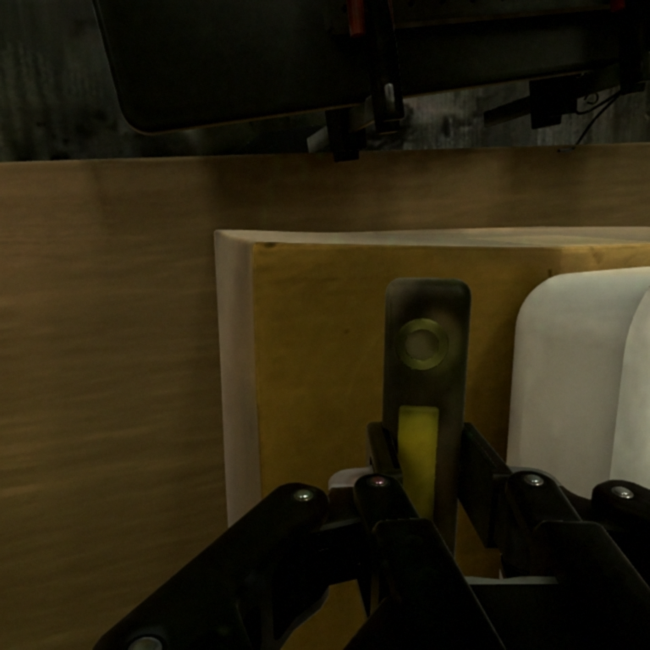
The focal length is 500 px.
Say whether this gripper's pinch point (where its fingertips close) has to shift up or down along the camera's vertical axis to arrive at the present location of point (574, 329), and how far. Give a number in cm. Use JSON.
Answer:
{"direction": "up", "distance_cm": 4.0}

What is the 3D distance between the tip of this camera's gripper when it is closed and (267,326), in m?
0.085

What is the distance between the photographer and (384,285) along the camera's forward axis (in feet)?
0.744

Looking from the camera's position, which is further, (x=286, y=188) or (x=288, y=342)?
(x=286, y=188)

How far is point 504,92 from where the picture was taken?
4.117 ft

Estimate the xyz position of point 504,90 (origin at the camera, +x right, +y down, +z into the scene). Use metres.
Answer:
(0.451, -0.592, 1.254)

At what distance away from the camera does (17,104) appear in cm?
97.7

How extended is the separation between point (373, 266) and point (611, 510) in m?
0.138

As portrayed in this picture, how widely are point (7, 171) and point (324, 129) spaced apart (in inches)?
11.12

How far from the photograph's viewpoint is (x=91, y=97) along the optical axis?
3.314 feet

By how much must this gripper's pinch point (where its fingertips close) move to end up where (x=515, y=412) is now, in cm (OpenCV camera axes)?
(6.0, 0.1, 7.3)

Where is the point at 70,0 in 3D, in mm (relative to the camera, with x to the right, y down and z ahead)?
(-496, -632, 969)

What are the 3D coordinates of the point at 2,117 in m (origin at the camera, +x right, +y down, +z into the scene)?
(-0.631, -0.407, 0.975)

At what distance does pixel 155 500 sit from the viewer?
48.5cm

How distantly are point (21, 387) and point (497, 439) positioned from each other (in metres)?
0.393

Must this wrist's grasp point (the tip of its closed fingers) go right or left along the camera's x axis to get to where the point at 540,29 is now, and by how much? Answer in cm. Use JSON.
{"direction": "right", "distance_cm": 14.8}

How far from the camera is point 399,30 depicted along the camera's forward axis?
0.382 meters

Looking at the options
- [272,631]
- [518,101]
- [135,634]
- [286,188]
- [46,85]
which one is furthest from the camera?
[46,85]

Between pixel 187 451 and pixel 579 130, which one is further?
pixel 579 130

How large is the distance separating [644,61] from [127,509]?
601 millimetres

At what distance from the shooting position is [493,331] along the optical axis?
0.816 feet

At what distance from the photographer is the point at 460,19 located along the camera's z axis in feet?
1.262

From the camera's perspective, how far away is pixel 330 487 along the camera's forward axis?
12.9 cm

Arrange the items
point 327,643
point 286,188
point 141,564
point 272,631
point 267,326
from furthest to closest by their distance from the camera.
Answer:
point 141,564
point 286,188
point 327,643
point 267,326
point 272,631

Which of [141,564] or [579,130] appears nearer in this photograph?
[141,564]

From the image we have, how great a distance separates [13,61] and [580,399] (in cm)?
117.3
